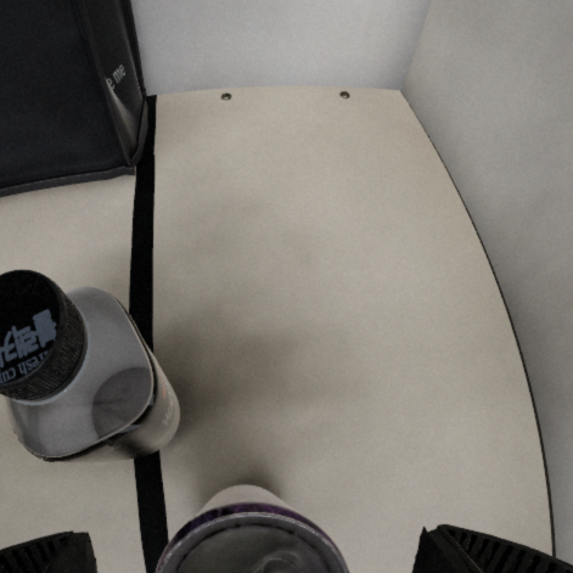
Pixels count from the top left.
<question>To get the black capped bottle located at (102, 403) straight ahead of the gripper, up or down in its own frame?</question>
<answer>Go up.</answer>
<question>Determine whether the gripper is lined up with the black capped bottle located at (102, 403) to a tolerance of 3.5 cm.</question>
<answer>No.</answer>
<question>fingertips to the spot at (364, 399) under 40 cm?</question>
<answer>Yes.</answer>
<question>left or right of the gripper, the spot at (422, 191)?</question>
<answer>Right!</answer>
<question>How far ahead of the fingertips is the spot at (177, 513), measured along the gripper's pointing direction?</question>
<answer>Estimated 12.7 cm.</answer>
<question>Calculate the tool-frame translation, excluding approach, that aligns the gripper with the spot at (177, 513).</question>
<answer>The gripper should go 4.6 cm to the left and 6.2 cm down.</answer>
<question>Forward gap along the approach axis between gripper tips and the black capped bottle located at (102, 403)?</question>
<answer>3.3 cm in the pointing direction.</answer>
